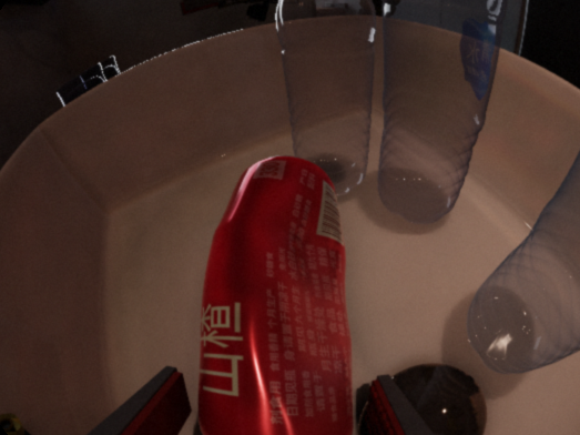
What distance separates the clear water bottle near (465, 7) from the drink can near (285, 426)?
~15.1 cm
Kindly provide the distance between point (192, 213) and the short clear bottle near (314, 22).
~16.1 cm
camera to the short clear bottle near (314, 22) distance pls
~9.0 cm
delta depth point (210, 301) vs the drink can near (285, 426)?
~3.0 cm
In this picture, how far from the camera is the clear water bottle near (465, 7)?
~5.1 cm
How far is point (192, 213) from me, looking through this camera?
~19.4 cm
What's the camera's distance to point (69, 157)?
~17.0 cm
